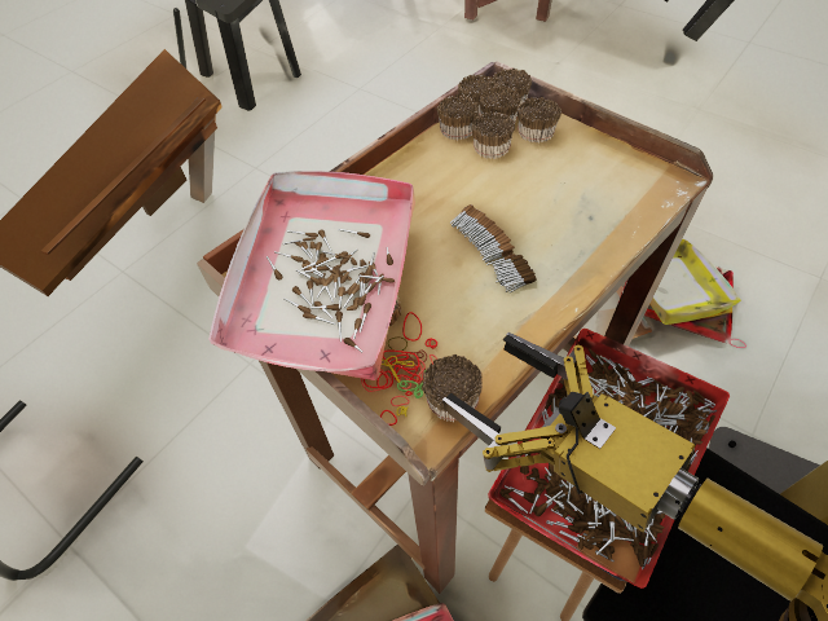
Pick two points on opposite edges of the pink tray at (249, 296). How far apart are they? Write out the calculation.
Real size ≈ 22.7 cm
Opposite edges: (235, 249), (399, 286)
Size in the image = √((399 - 235)² + (286 - 249)²) = 168 px
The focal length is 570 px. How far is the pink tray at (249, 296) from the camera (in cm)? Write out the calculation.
Distance = focal length × real size / size in the image = 570 × 22.7 / 168 = 77.0 cm
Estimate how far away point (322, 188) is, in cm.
88.9
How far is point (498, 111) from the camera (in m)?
1.017
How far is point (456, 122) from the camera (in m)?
1.010
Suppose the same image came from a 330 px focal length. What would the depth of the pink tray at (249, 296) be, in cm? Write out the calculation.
Distance = focal length × real size / size in the image = 330 × 22.7 / 168 = 44.6 cm
